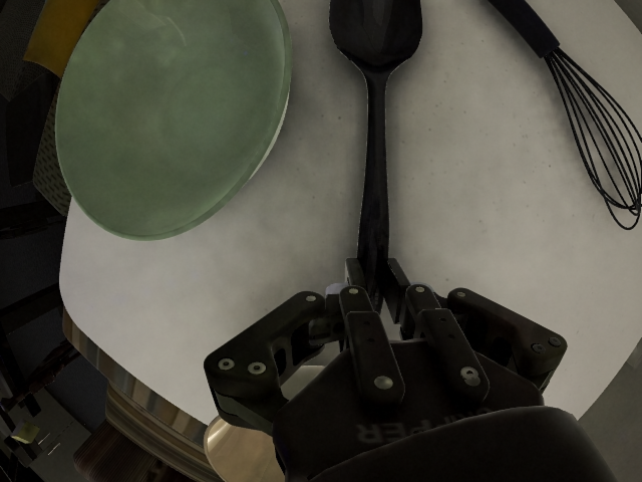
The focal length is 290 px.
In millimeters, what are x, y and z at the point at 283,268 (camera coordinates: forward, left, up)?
(198, 26, -19)

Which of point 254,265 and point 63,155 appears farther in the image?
point 254,265

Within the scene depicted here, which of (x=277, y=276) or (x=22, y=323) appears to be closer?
(x=277, y=276)

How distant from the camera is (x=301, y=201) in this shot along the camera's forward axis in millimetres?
187

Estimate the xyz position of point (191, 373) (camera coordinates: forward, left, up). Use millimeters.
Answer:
(230, 118, -120)

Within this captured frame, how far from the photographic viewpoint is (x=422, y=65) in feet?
0.523

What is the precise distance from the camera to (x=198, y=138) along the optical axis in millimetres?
180

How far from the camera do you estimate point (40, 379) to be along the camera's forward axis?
28.8cm

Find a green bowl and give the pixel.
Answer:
[204,110]

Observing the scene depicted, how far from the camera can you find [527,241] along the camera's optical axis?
0.177 metres

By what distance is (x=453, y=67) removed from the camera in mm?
157

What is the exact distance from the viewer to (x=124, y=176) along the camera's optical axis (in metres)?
0.159

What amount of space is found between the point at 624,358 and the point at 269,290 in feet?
1.313

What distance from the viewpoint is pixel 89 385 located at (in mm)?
1224

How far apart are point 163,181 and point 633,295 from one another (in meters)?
0.434

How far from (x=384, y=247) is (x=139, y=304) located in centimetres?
21.0

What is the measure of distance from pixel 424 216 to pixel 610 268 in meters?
0.197

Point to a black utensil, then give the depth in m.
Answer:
[357,22], 0.141 m

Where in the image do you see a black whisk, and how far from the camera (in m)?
[527, 19], 0.119 m

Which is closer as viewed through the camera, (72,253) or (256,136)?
(256,136)
